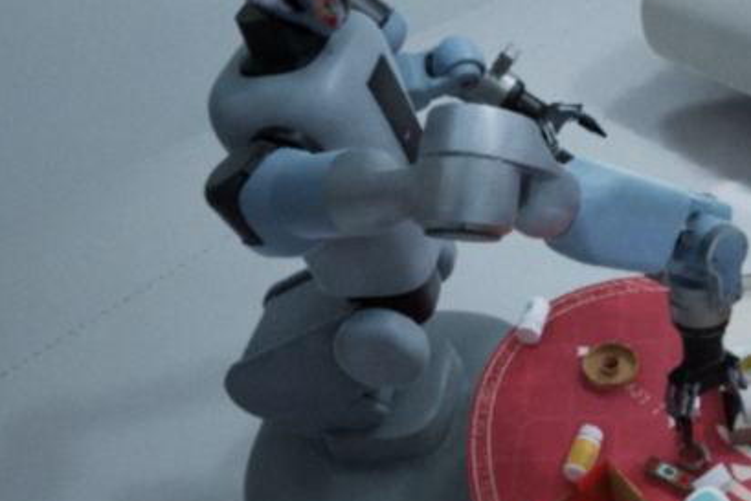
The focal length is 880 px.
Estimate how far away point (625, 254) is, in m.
0.890
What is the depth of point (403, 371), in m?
1.314
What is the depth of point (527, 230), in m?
0.819
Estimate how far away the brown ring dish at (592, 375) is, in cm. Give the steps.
Physical span ≈ 8.3 cm
Edges: (584, 372), (636, 359)
Span in pixels = √((636 - 584)² + (372 - 359)²) = 54 px
Depth = focal length × physical span / span in pixels = 880 × 8.3 / 54 = 135.3 cm
